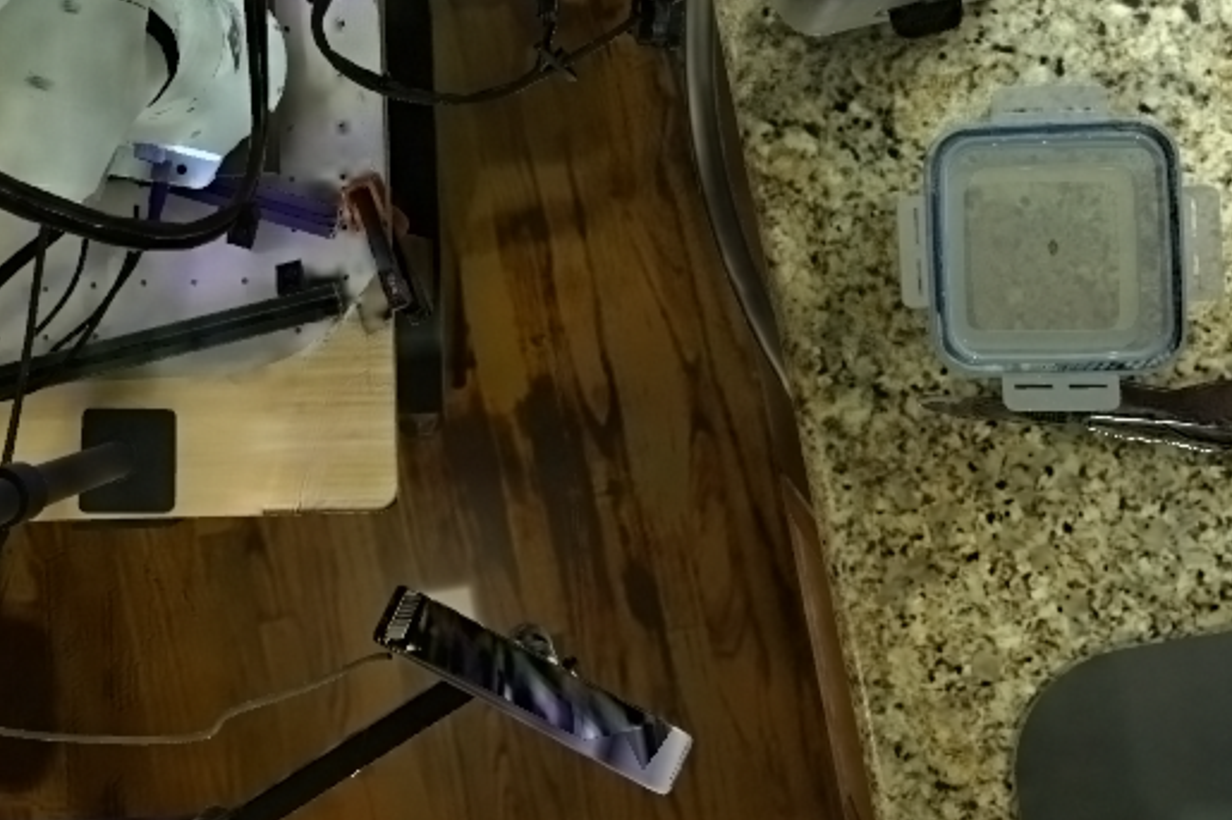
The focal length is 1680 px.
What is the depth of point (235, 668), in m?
2.192
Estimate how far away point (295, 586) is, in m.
2.187
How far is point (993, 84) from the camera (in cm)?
122.6
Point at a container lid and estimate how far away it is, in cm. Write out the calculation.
Location: (1132, 204)
Edges: (923, 159), (1186, 334)
Size in pixels = sqrt((1186 - 923)^2 + (334 - 159)^2) = 316 px
Real size ≈ 21.2 cm
Distance from the camera = focal length * real size / size in pixels = 1680 * 21.2 / 316 = 112.7 cm
